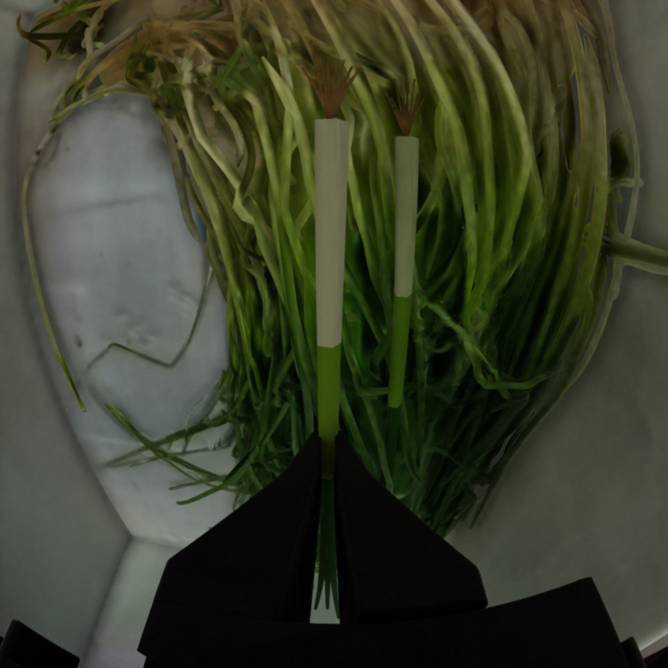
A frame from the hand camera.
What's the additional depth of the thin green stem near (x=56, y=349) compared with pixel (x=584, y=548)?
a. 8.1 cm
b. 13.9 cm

a.

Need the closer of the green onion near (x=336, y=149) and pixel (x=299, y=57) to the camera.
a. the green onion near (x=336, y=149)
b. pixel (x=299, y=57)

a.

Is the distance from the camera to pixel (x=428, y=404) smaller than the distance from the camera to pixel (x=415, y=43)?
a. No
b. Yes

a.

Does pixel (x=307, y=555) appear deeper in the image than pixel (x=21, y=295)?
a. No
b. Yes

a.

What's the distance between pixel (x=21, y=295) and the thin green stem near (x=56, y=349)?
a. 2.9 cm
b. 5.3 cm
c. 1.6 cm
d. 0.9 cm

b.

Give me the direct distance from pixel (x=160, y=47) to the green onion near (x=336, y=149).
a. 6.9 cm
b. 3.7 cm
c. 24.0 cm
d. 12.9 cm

d.

